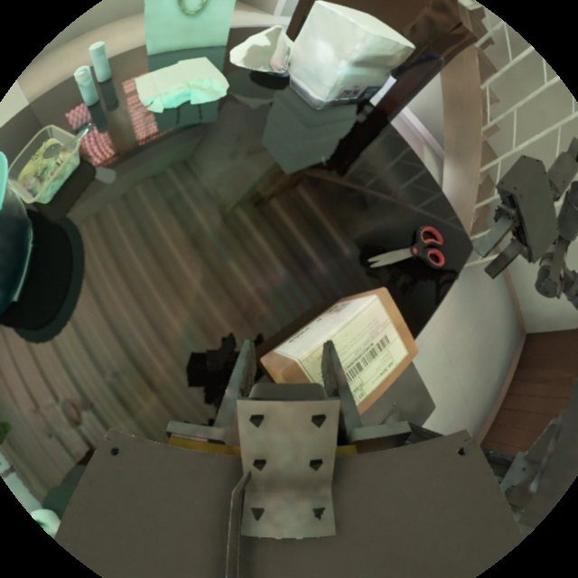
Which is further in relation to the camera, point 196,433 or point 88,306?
point 88,306

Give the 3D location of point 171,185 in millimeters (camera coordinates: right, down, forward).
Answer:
(-155, -136, 264)

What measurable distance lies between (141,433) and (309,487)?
0.26 m

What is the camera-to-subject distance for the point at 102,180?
0.23 m

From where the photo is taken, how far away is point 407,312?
34.0 cm

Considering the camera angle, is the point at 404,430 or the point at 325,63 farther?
the point at 325,63

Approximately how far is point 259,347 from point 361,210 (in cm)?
25.2

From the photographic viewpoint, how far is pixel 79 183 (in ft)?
0.73

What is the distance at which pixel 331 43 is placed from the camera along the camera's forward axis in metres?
0.22

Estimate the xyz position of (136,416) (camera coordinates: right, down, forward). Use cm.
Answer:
(-17.8, 15.0, 20.9)

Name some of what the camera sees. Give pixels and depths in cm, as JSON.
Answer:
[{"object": "clear food container", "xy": [51, 184], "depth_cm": 18.6}, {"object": "serving spoon", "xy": [78, 137], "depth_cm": 18.5}, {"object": "white boxy package", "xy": [358, 45], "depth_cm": 19.9}, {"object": "crumpled packaging", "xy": [257, 49], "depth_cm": 27.0}]

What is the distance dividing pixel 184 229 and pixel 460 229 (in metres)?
0.55

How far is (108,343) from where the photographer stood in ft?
0.70

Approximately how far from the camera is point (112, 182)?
239 mm

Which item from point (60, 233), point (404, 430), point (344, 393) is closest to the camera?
point (404, 430)

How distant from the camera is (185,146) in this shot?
27.8cm

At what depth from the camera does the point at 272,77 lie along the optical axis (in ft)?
1.15

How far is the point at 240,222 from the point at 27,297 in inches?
12.84
